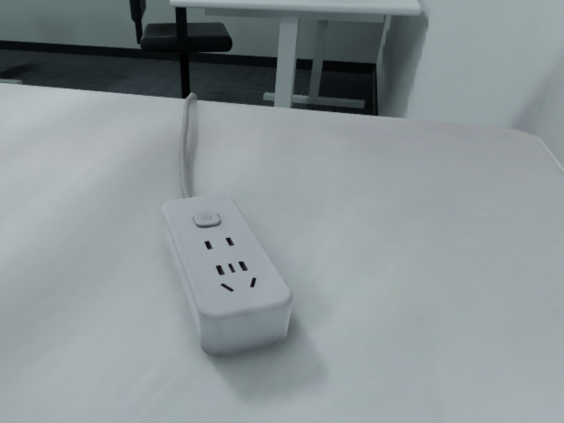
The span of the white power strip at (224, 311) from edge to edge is 54 millimetres.
